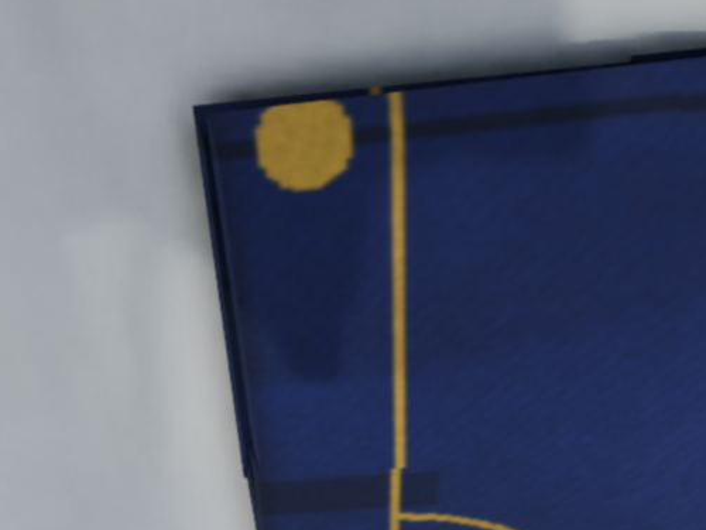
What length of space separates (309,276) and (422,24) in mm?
46

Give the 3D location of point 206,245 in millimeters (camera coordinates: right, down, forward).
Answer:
(-29, -4, 114)

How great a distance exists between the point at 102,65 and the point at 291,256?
4.6 cm

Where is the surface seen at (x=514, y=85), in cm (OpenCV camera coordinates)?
(2.4, -2.8, 10.4)

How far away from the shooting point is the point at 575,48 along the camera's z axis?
0.111 meters

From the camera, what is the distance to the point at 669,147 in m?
0.111

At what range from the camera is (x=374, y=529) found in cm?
13.6

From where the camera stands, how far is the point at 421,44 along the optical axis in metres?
0.107

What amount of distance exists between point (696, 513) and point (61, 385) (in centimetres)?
14.4

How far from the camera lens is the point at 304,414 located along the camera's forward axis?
12.1 centimetres

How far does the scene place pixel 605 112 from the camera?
0.107 metres

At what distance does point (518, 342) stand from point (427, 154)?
0.042 meters

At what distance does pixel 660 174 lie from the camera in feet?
0.369

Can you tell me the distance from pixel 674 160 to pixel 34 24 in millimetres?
108

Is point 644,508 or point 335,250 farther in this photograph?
point 644,508

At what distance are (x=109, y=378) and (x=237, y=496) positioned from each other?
4.3cm

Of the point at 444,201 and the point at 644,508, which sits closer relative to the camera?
the point at 444,201

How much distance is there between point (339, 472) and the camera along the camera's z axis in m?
0.128

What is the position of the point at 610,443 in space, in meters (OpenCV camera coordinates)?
(0.052, 0.038, 0.134)

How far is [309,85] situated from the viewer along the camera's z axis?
10.6 centimetres
